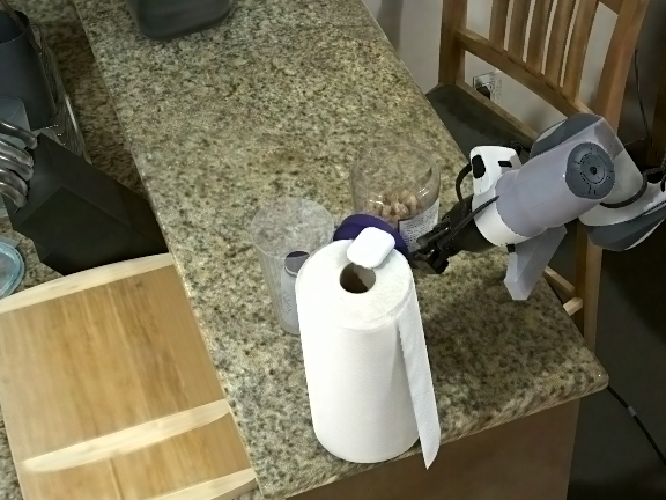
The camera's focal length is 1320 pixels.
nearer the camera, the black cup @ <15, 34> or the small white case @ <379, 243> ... the small white case
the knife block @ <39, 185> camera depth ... 2.00 m
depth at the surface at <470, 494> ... 1.94 m
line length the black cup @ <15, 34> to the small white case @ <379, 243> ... 1.03 m
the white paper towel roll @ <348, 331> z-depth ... 1.51 m
